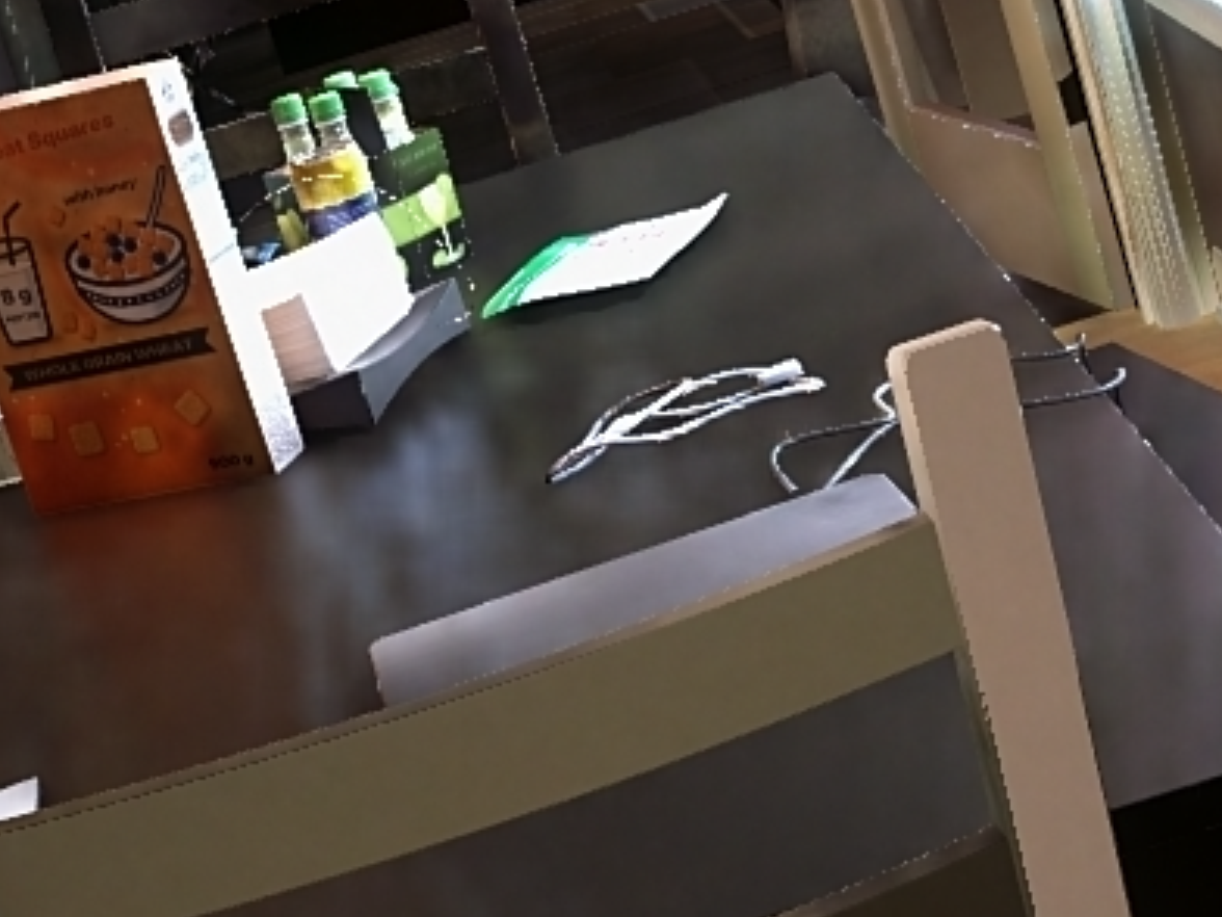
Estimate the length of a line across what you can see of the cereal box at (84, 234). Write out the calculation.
Physical size ≈ 29.1 cm
Opposite edges: (37, 88), (169, 492)
Size in the image = √((169 − 37)² + (492 − 88)²) = 425 px
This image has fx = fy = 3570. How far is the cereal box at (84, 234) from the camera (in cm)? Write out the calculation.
Depth = focal length × physical size ÷ size in the image = 3570 × 29.1 ÷ 425 = 244.4 cm
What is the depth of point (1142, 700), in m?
1.60
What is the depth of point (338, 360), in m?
2.48
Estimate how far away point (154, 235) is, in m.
2.38
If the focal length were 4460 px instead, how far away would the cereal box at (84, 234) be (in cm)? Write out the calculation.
Depth = focal length × physical size ÷ size in the image = 4460 × 29.1 ÷ 425 = 305.4 cm
